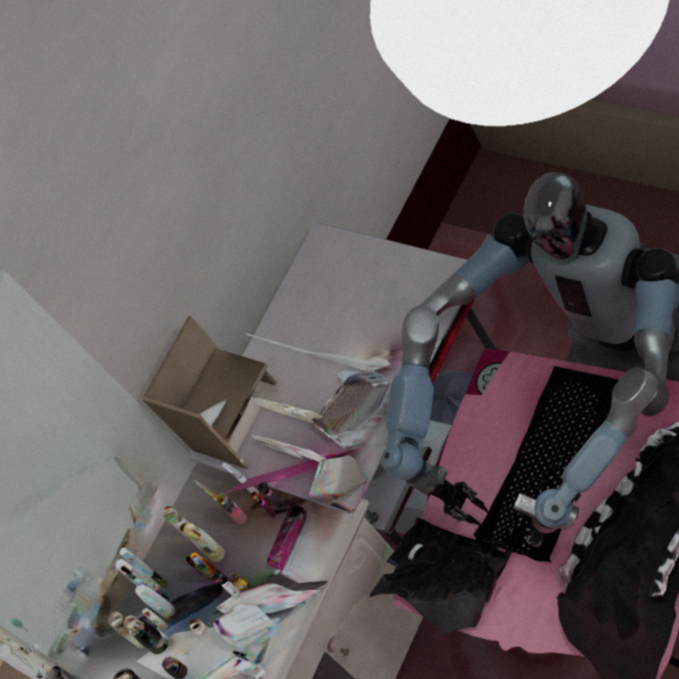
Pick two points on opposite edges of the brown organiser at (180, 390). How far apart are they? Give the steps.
Real size ≈ 28.6 cm
Opposite edges: (188, 445), (238, 354)
Size in pixels = √((238 − 188)² + (445 − 354)²) = 104 px
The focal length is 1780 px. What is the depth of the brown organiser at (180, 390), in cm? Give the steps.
Depth = focal length × real size / size in pixels = 1780 × 28.6 / 104 = 489.5 cm
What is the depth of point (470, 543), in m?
4.76
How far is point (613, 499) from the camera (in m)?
4.69
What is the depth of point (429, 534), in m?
4.80
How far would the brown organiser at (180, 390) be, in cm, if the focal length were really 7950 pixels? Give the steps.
Depth = focal length × real size / size in pixels = 7950 × 28.6 / 104 = 2186.2 cm
